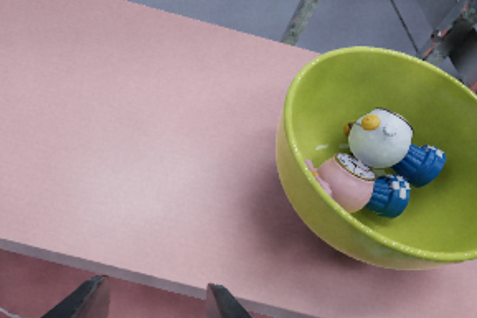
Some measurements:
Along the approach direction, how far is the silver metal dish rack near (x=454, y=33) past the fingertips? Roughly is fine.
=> 25 cm
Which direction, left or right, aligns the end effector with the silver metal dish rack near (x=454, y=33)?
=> right
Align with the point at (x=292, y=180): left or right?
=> right
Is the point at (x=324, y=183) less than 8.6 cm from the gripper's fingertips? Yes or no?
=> no
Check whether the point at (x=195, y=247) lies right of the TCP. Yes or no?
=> yes
